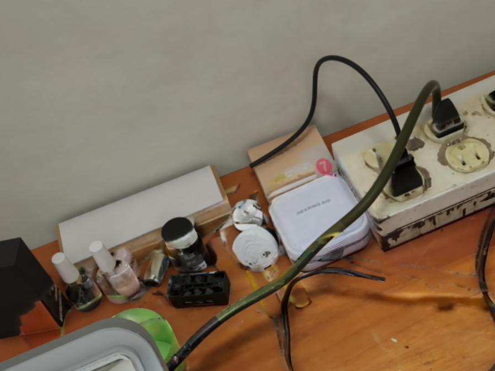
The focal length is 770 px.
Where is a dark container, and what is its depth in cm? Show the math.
Location: (183, 259)
Edge pixels: (167, 254), (201, 237)
Size in pixels = sqrt((201 - 167)**2 + (254 - 237)**2) = 38 px
Actual size ~ 3.2 cm
Distance from the camera = focal length * actual size / size in pixels = 770 * 3.2 / 38 = 64.8 cm
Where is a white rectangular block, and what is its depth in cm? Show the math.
Location: (126, 216)
Edge pixels: (62, 245), (217, 183)
Size in pixels = sqrt((217 - 62)**2 + (245 - 183)**2) = 167 px
Actual size ~ 14.8 cm
Distance from the camera = focal length * actual size / size in pixels = 770 * 14.8 / 167 = 68.2 cm
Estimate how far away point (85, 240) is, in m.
0.684
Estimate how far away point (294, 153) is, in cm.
69.6
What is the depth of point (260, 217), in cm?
66.5
